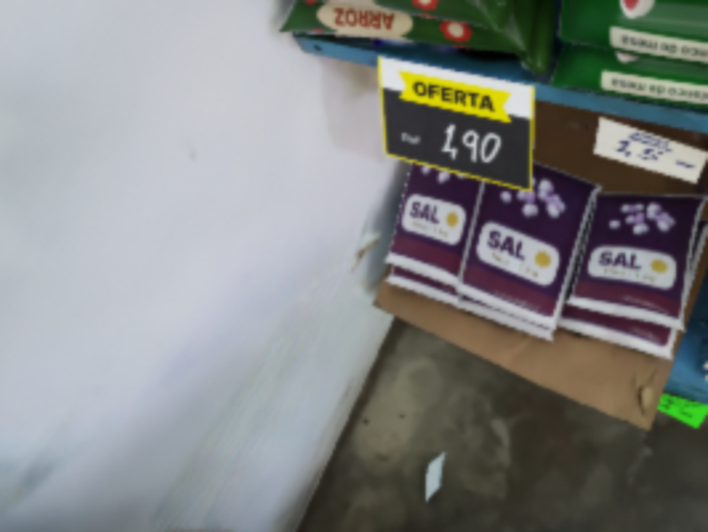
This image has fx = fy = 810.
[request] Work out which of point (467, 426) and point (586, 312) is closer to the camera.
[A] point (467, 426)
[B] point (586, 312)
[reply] [B] point (586, 312)
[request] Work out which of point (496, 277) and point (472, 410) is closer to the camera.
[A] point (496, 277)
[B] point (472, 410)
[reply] [A] point (496, 277)
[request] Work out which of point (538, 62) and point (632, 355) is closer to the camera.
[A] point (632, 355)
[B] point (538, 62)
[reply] [B] point (538, 62)
